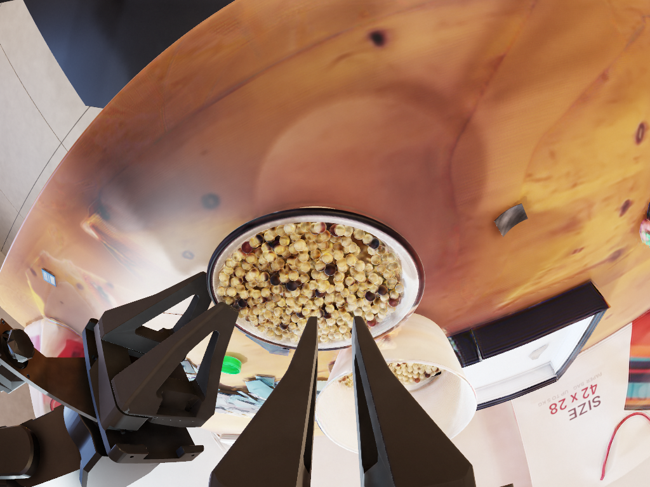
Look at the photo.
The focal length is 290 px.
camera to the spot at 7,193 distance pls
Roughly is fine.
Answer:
around 93 centimetres
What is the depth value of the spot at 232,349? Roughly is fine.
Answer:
around 28 centimetres
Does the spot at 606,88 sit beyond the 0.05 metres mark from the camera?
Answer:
yes
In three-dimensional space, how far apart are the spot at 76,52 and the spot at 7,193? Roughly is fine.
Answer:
around 128 centimetres
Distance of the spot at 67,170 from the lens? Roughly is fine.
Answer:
around 14 centimetres
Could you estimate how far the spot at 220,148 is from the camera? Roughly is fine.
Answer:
around 14 centimetres
